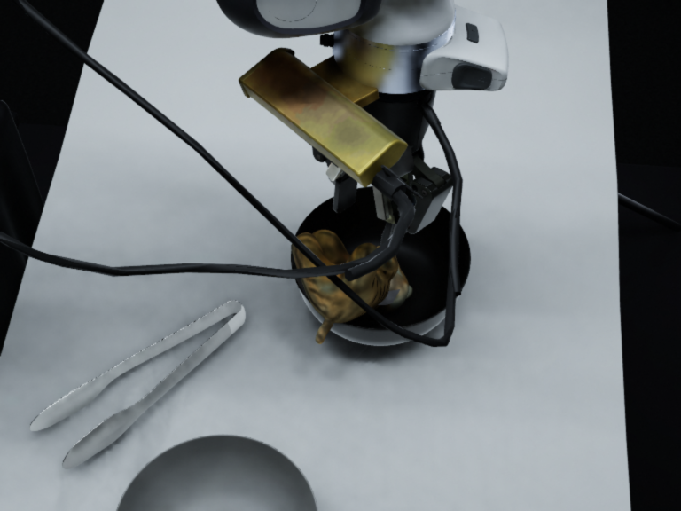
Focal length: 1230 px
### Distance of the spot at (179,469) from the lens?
4 ft

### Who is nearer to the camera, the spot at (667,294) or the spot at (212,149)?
the spot at (212,149)

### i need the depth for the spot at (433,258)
4 ft

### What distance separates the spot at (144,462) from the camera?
4 ft

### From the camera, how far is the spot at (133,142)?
4 ft

